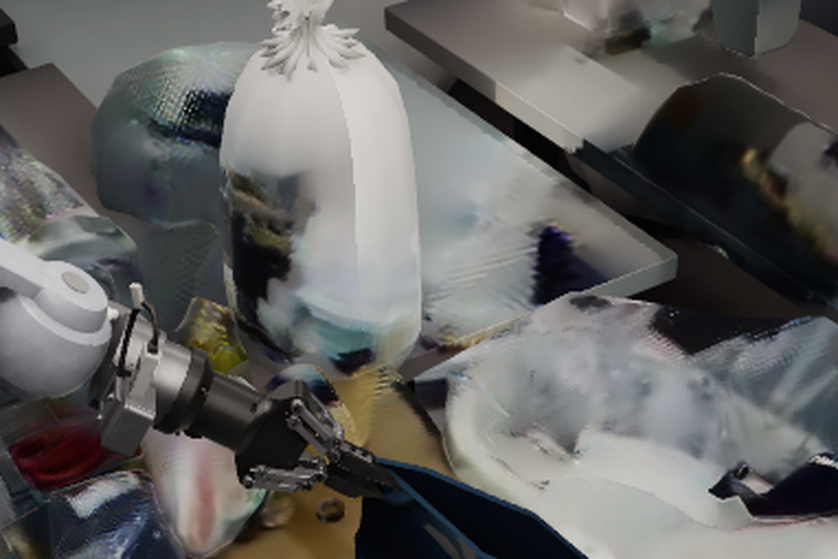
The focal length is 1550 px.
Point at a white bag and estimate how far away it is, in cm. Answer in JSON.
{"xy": [316, 290], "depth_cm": 175.6}
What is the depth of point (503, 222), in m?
2.220
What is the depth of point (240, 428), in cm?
115.2
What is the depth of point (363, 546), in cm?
127.8
